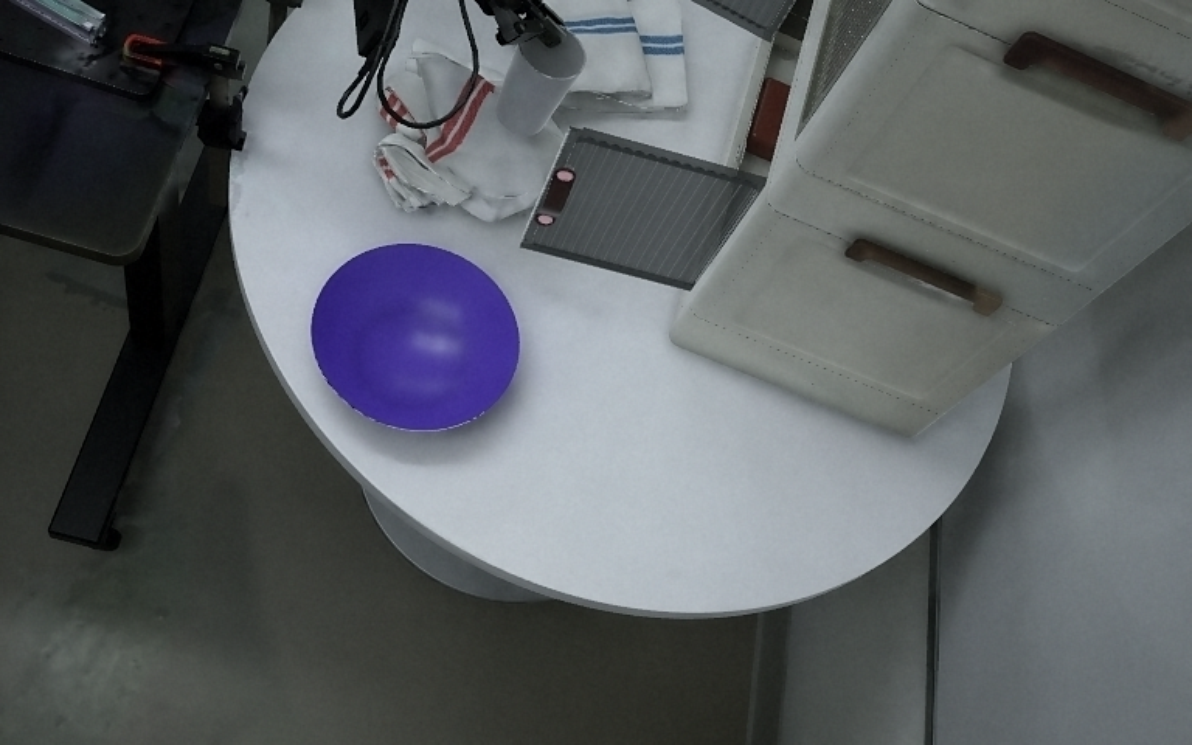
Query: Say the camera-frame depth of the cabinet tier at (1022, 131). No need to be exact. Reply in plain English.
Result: 0.95 metres.
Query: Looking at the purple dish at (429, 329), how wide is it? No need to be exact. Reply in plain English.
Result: 0.20 metres wide.
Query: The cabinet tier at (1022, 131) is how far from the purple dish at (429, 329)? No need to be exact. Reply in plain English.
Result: Around 0.60 metres, point to point.
